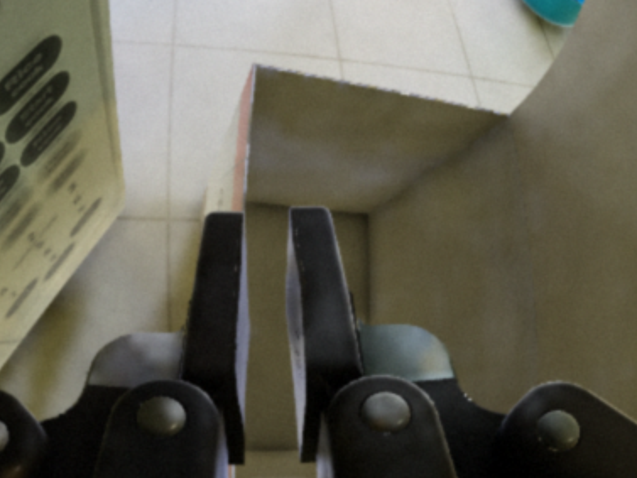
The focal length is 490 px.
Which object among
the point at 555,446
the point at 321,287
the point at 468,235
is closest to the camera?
the point at 555,446

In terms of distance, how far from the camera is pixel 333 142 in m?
0.183

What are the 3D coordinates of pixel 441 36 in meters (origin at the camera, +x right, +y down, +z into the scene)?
(0.097, -0.150, 0.338)

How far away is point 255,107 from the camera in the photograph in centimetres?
15.6

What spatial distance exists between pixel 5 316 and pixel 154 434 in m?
0.125

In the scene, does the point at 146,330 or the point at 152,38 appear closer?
the point at 146,330

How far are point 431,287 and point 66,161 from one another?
15.4cm

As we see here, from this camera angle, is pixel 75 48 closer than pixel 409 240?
Yes

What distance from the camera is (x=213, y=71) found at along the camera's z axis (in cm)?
26.9

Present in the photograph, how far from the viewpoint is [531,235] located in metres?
0.150

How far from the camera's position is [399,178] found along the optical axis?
0.221m

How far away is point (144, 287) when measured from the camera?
23.0 cm

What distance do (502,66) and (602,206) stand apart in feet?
0.938

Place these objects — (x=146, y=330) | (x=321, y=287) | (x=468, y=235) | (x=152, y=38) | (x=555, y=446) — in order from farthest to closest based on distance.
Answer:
(x=152, y=38)
(x=146, y=330)
(x=468, y=235)
(x=321, y=287)
(x=555, y=446)

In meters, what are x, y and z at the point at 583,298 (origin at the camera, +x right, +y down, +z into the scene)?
(0.072, 0.019, 0.119)

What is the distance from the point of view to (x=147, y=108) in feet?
0.822

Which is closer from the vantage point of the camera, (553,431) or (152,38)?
(553,431)

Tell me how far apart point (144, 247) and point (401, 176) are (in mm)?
131

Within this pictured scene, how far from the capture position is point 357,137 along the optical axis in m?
0.179

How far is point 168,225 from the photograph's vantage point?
0.791ft

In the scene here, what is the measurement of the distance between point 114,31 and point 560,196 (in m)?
0.254

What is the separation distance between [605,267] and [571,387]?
7.3cm

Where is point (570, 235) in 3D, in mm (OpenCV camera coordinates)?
(72, 2, 127)
